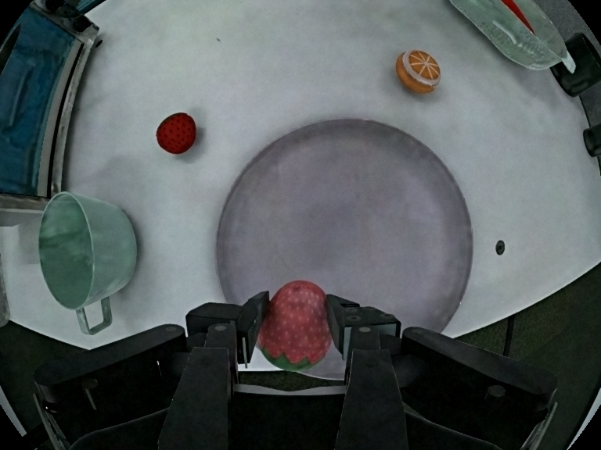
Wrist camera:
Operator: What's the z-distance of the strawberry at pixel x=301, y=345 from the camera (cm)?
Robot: Roughly 12.6 centimetres.
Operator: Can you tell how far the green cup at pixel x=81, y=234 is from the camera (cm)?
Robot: Roughly 23.3 centimetres.
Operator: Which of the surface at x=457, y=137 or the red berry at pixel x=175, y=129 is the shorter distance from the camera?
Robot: The red berry at pixel x=175, y=129.
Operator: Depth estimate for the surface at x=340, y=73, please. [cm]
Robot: Roughly 24.1 centimetres.
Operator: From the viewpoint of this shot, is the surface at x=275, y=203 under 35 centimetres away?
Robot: Yes.
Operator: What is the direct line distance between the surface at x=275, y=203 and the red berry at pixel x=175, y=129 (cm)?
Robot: Roughly 12.8 centimetres.
